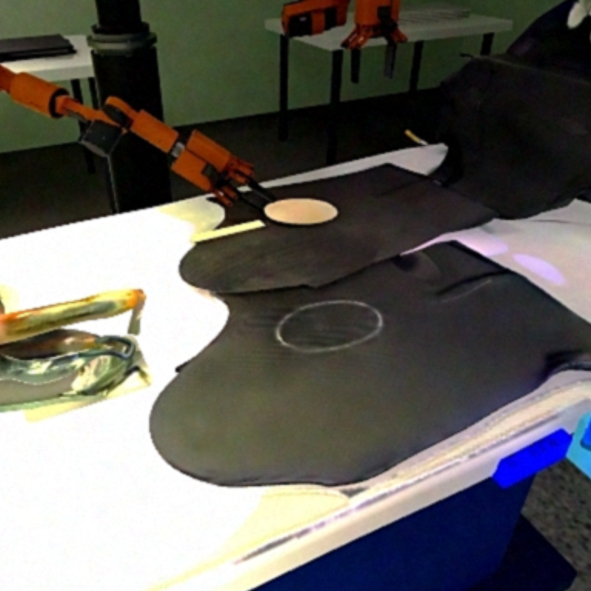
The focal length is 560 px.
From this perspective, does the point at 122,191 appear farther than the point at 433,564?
Yes

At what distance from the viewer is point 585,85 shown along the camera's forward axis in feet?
3.665

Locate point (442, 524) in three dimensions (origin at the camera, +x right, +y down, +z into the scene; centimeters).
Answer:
(25.0, 39.1, 98.9)

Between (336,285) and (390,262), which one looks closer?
(336,285)

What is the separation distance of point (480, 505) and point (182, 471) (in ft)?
2.109

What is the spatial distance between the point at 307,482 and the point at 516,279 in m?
0.498

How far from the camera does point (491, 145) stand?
1253 millimetres

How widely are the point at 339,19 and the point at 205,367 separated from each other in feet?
2.931

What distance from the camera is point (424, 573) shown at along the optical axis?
106.5 centimetres

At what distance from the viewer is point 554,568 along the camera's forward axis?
1271 millimetres

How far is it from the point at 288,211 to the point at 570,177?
549 millimetres

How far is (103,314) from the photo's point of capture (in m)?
0.681

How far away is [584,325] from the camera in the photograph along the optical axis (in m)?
0.803

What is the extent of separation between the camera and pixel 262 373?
2.417ft

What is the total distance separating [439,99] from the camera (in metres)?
1.366

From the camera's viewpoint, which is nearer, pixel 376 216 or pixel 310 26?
pixel 376 216

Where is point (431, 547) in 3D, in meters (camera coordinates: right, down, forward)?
(0.238, 0.443, 1.018)

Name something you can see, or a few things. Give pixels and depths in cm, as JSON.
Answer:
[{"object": "cream oval disc", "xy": [282, 214], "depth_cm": 109.0}, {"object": "black fabric", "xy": [240, 419], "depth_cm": 66.9}]
